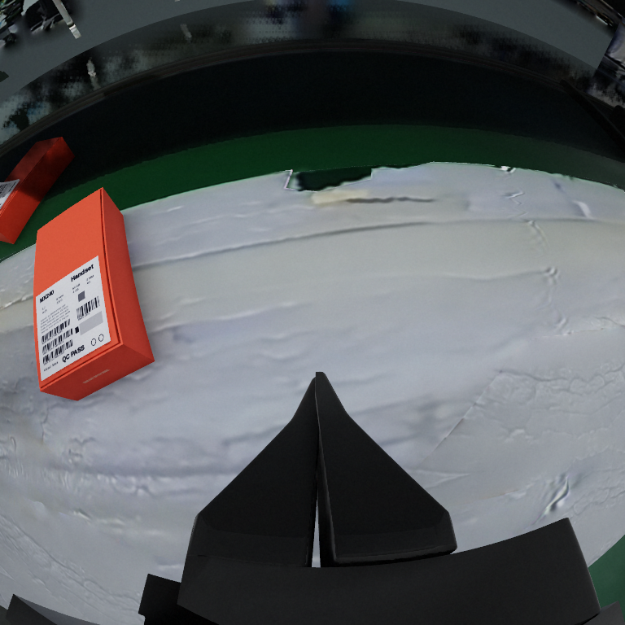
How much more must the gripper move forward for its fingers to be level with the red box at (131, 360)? about 6.9 centimetres
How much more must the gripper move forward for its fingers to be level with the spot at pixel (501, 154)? about 33.1 centimetres
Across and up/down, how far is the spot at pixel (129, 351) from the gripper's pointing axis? 13.3 centimetres to the left, 3.7 centimetres down
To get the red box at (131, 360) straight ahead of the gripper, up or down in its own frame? down
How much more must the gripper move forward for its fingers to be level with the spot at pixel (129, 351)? about 6.3 centimetres
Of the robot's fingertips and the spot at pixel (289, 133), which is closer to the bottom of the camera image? the robot's fingertips
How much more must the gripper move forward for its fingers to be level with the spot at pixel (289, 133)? about 32.6 centimetres
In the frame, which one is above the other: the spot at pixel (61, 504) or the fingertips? the fingertips
